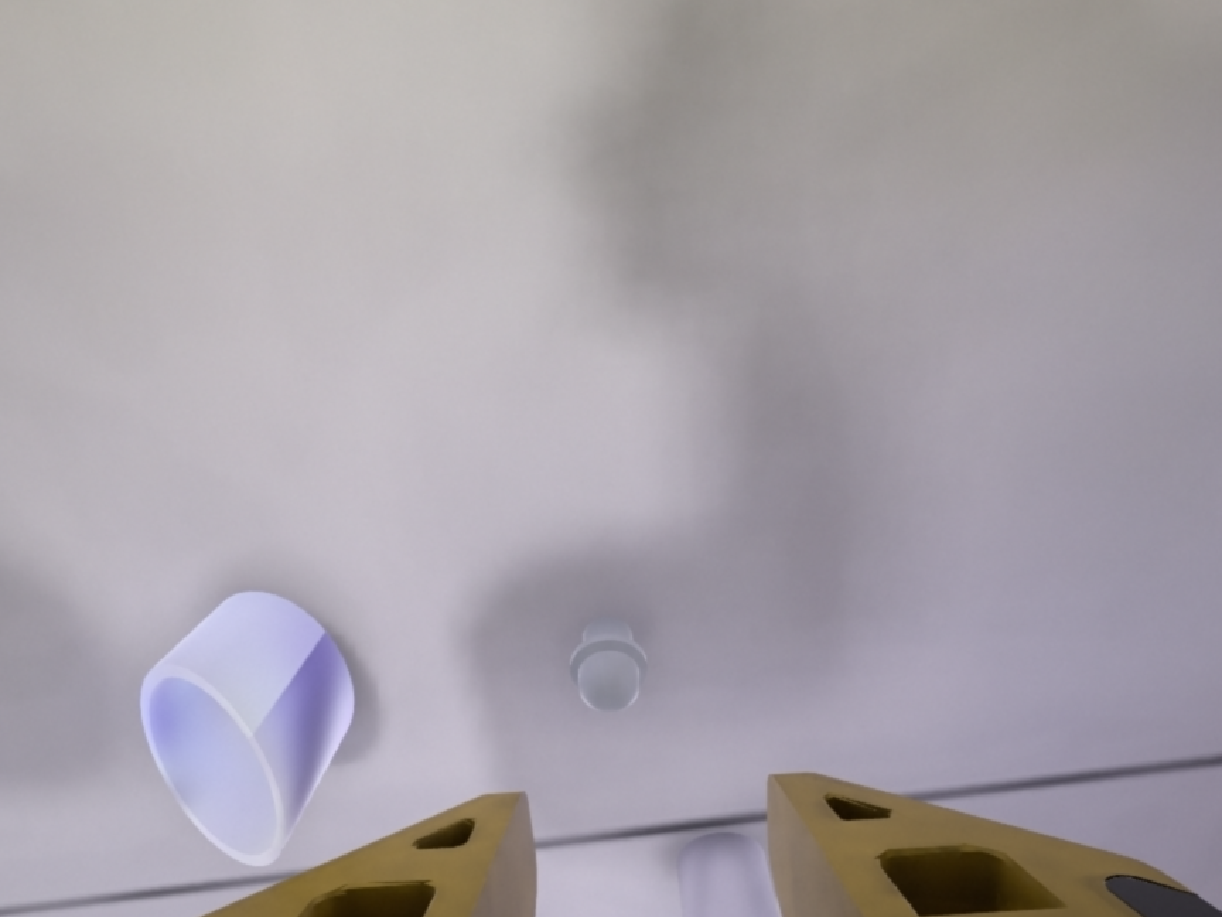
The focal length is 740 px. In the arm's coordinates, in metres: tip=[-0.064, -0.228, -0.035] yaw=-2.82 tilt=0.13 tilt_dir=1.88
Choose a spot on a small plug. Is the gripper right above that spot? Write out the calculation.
Small plug: at (604, 682)
Where the gripper would land: (635, 662)
Offset right in the image ≈ -0.004 m
Offset up in the image ≈ 0.009 m, ignoring height (the point only appears below the landing spot because of the viewpoint)
Image right, in the arm's axes = (cos(yaw), sin(yaw)) = (cos(-2.82), sin(-2.82)) = (-0.949, -0.316)
Image up, in the arm's axes = (-sin(yaw), cos(yaw)) = (0.316, -0.949)
Move = offset right × image right + offset up × image up = -0.004 × (-0.949, -0.316) + 0.009 × (0.316, -0.949) = (0.007, -0.007) m
Goal = tip + move = (-0.064, -0.228) + (0.007, -0.007) = (-0.057, -0.235) m
Distance to move = √(0.007² + (-0.007)²) = 0.010 m
Lined up (within 0.02 m)? 0.010 < 0.02, so yes
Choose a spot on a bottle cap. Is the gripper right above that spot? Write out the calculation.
Bottle cap: at (269, 728)
Where the gripper would land: (635, 662)
Offset right in the image ≈ -0.047 m
Offset up in the image ≈ 0.010 m, ignoring height (the point only appears below the landing spot because of the viewpoint)
Image right, in the arm's axes = (cos(yaw), sin(yaw)) = (cos(-2.82), sin(-2.82)) = (-0.949, -0.316)
Image up, in the arm's axes = (-sin(yaw), cos(yaw)) = (0.316, -0.949)
Move = offset right × image right + offset up × image up = -0.047 × (-0.949, -0.316) + 0.010 × (0.316, -0.949) = (0.048, 0.005) m
Goal = tip + move = (-0.064, -0.228) + (0.048, 0.005) = (-0.016, -0.223) m
Distance to move = √(0.048² + 0.005²) = 0.048 m
Lined up (within 0.02 m)? 0.048 ≥ 0.02, so no
